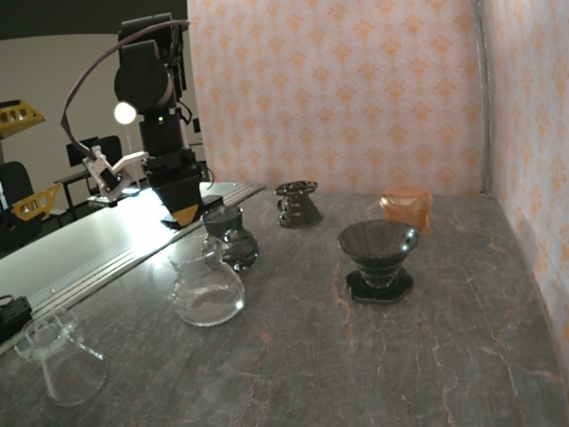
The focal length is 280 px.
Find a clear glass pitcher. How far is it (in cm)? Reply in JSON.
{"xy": [200, 276], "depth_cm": 32.1}
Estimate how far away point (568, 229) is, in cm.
24.2
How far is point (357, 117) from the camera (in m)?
0.810
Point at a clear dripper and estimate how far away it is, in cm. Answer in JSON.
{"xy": [79, 381], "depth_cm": 18.3}
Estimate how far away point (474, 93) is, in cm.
66.2
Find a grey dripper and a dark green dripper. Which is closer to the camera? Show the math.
Grey dripper: at (389, 246), depth: about 39.1 cm
Dark green dripper: at (296, 192), depth: about 60.9 cm
Compare the depths: 39.1 < 60.9
Answer: grey dripper
